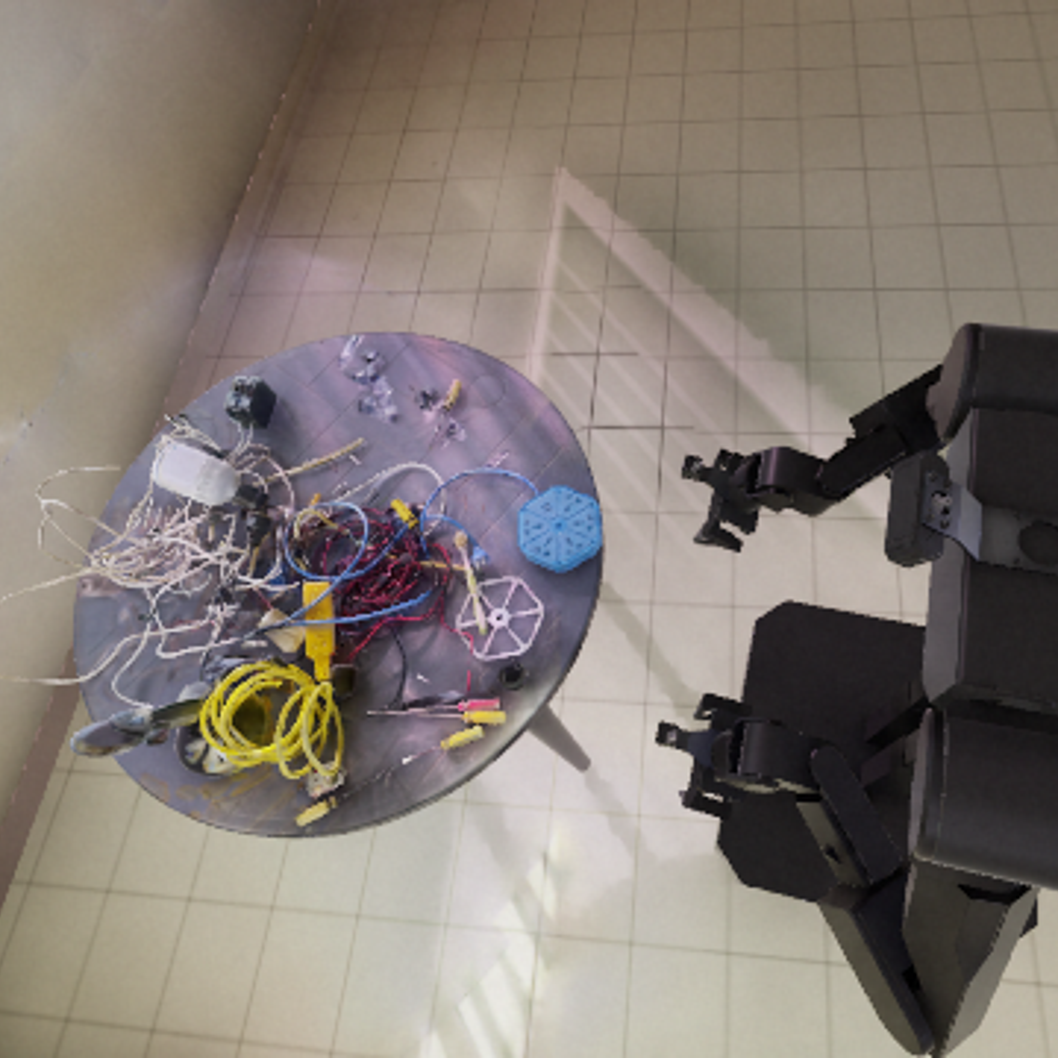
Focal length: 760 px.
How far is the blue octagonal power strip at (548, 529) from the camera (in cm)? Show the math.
True size ≈ 14.7 cm
Edges: (517, 529), (602, 529)
Size in the image = 602 - 517 = 85 px
Distance = focal length · true size / size in the image = 760 · 14.7 / 85 = 131.4 cm
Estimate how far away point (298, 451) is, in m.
1.440
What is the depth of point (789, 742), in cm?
85.3
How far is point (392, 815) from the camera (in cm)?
114.4
